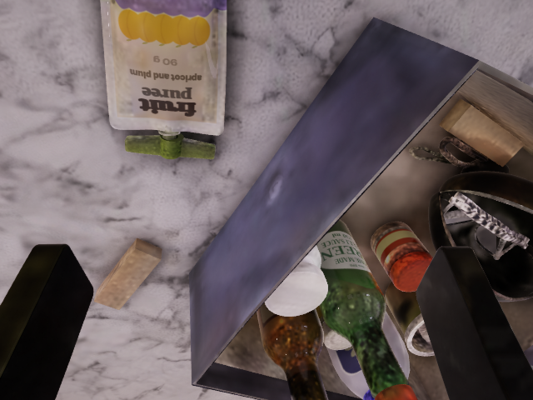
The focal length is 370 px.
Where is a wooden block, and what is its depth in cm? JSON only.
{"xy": [111, 296], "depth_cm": 34.2}
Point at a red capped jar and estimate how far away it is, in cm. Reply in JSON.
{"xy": [389, 236], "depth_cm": 35.0}
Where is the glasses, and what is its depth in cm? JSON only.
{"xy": [471, 213], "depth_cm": 32.6}
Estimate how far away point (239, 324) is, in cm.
23.9
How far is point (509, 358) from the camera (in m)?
0.066
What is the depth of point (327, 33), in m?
0.259
